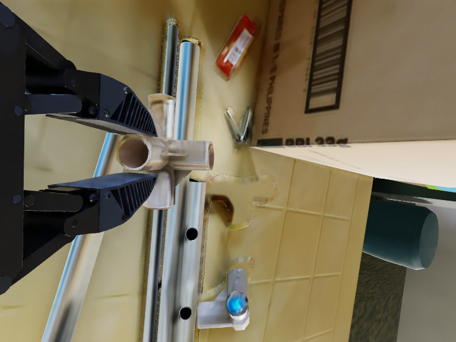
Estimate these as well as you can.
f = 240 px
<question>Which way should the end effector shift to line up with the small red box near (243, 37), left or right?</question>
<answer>right</answer>
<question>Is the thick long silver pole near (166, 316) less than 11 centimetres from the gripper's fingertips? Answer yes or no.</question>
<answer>no</answer>
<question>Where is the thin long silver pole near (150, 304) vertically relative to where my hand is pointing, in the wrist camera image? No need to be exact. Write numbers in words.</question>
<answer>fifteen centimetres down</answer>
